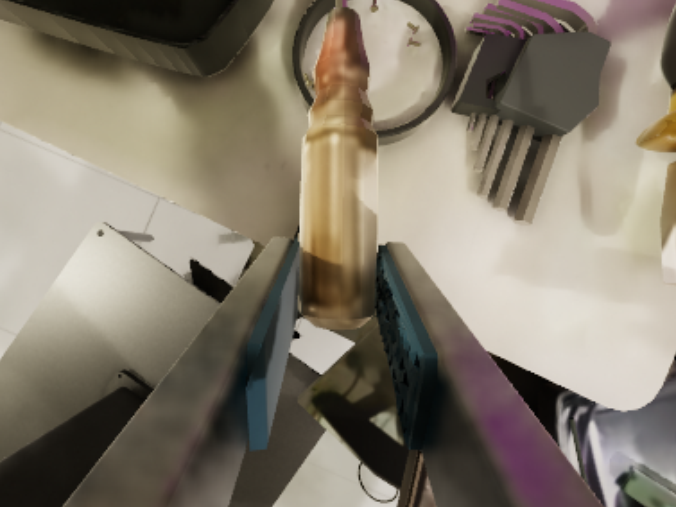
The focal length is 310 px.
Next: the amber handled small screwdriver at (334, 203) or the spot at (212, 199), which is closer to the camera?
The amber handled small screwdriver at (334, 203), I think.
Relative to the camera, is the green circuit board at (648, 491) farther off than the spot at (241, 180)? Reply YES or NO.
YES
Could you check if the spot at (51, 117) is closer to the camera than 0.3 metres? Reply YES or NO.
YES
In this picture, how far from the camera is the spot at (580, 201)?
Roughly 178 millimetres from the viewpoint.
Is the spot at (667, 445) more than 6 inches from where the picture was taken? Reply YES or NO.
YES
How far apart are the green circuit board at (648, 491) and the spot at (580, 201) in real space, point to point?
My estimate is 201 millimetres.
